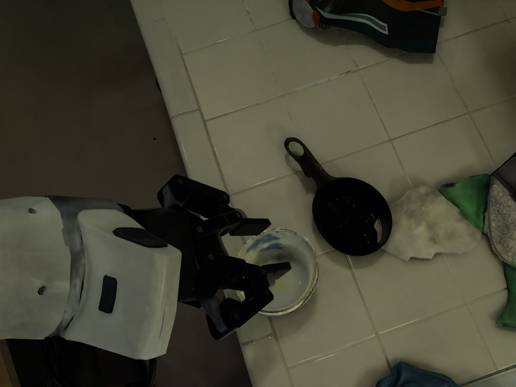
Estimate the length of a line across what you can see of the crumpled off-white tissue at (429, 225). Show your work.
True size ≈ 8.4 cm
Edges: (425, 185), (433, 255)
Size in pixels = √((433 − 425)² + (255 − 185)²) = 70 px
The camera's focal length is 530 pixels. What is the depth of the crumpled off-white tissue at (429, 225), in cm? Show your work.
Distance = focal length × true size ÷ size in pixels = 530 × 8.4 ÷ 70 = 63.6 cm
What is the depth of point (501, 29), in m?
0.73
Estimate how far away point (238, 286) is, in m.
0.44
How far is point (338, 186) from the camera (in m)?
0.64
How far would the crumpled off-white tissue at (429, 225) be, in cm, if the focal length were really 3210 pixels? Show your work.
Distance = focal length × true size ÷ size in pixels = 3210 × 8.4 ÷ 70 = 385.2 cm
